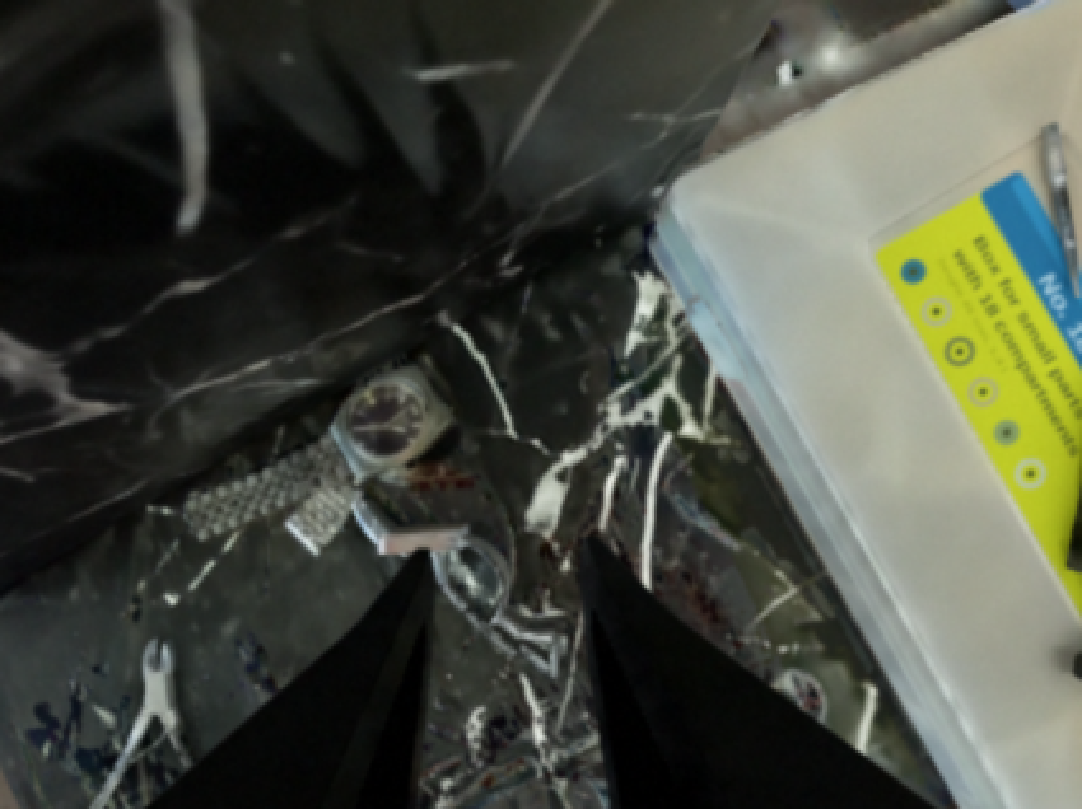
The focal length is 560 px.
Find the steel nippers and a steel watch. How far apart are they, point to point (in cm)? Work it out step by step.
Steel nippers: pixel (156, 680), depth ≈ 21.4 cm
Steel watch: pixel (395, 398), depth ≈ 20.6 cm
Offset across the image ≈ 14.3 cm
Depth offset = 21.4 - 20.6 = 0.8 cm
Distance = sqrt(offset across the image^2 + depth offset^2) = sqrt(14.3^2 + 0.8^2) = 14.3 cm
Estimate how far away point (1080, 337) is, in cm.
15.3
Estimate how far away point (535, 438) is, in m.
0.213
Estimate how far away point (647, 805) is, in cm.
9.2
